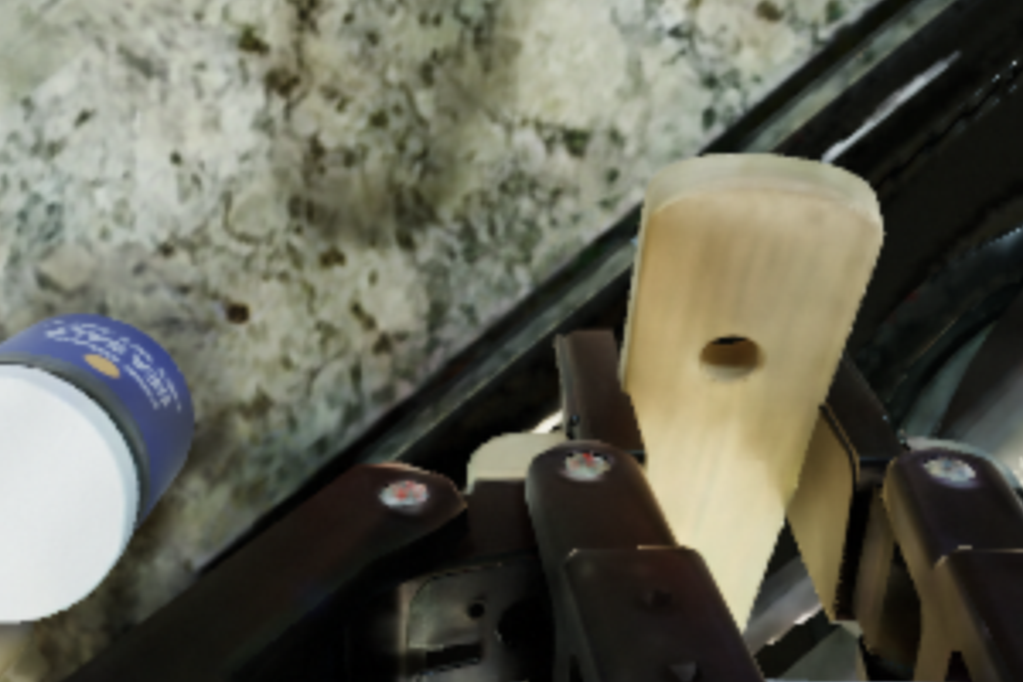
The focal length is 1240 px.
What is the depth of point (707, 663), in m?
0.09
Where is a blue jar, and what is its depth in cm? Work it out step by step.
Location: (155, 410)
Edge pixels: (30, 326), (180, 470)
Span in the image = sqrt((180 - 30)^2 + (470 - 326)^2) = 208 px
Physical span ≈ 5.9 cm
Distance = focal length * physical span / span in the image = 1240 * 5.9 / 208 = 35.2 cm
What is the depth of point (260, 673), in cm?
9.6
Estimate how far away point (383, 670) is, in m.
0.12
